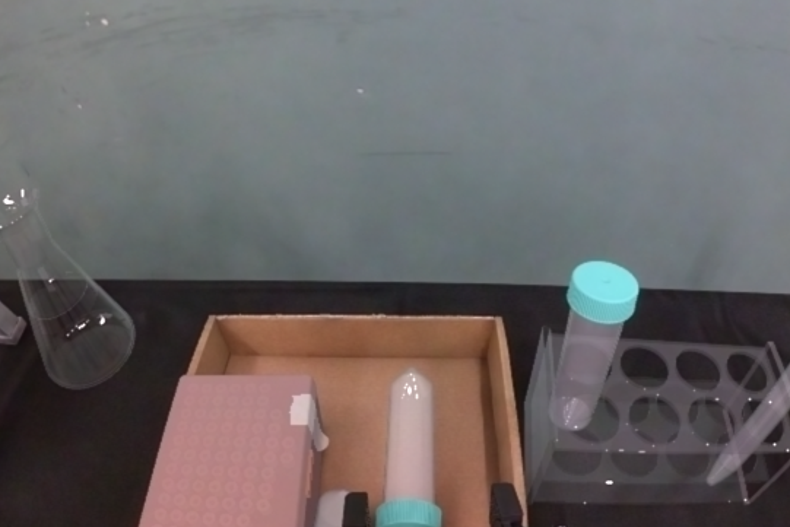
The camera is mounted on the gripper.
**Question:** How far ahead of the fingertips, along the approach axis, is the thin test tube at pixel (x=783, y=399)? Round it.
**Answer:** 0.05 metres.

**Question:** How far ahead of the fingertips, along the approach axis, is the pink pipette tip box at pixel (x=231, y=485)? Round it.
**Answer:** 0.06 metres.

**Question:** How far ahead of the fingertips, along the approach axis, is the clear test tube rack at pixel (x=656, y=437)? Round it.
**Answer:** 0.09 metres.

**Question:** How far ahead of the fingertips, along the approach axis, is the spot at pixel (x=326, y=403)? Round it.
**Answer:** 0.16 metres.

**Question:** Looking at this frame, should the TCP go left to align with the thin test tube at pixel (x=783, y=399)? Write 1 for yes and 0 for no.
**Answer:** 0

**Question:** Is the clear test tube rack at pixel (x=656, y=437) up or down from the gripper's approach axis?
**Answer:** Down.

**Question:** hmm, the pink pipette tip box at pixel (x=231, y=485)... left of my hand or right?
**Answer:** Left.

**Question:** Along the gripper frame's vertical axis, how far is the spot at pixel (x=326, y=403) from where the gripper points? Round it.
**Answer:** 0.04 metres down.

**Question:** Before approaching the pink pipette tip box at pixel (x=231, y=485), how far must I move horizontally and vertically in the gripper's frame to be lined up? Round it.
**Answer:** 0.09 metres left, then 0.04 metres down.

